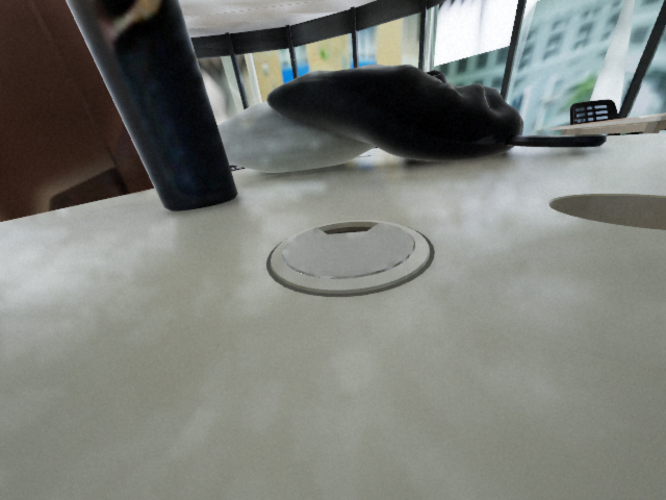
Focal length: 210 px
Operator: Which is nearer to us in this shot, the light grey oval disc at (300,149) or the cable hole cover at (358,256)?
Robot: The cable hole cover
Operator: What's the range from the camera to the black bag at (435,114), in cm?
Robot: About 27.4 cm
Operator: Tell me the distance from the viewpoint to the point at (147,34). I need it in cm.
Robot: About 14.8 cm
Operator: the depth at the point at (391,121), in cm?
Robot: About 26.9 cm
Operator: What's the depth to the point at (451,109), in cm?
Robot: About 27.9 cm
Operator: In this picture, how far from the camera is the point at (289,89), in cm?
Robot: About 28.2 cm
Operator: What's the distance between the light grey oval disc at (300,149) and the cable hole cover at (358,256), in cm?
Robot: About 35.8 cm
